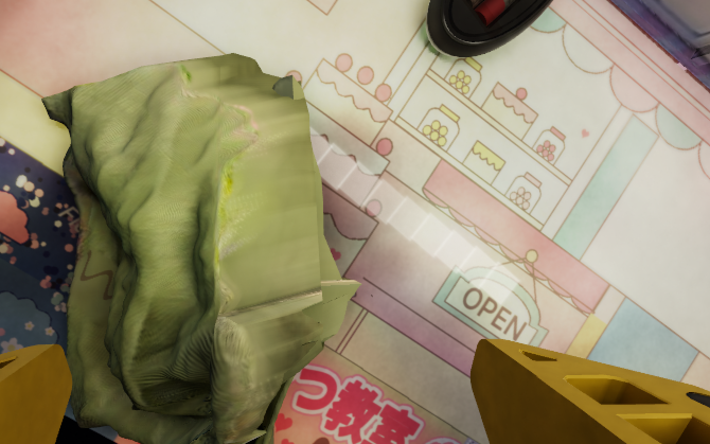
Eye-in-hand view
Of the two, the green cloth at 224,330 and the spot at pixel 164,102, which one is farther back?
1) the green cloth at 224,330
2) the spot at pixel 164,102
2

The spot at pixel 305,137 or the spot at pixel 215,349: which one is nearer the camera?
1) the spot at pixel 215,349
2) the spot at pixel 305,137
1

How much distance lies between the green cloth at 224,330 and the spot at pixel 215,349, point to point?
0.6 centimetres

